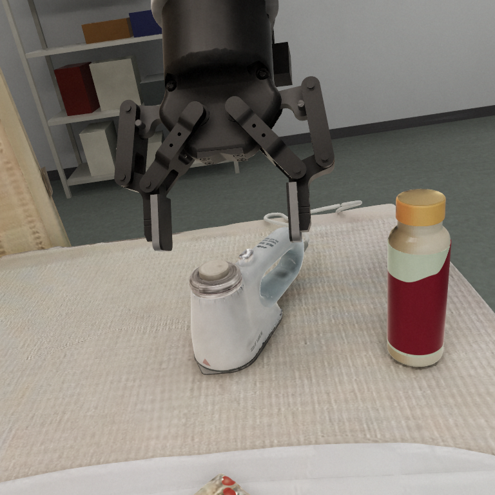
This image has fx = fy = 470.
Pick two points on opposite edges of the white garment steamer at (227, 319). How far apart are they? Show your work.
Real size ≈ 15.1 cm
Opposite edges: (207, 375), (254, 246)
Size in pixels = √((254 - 207)² + (375 - 246)²) = 137 px
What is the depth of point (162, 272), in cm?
69.7
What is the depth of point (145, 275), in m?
0.69
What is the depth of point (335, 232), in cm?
73.8
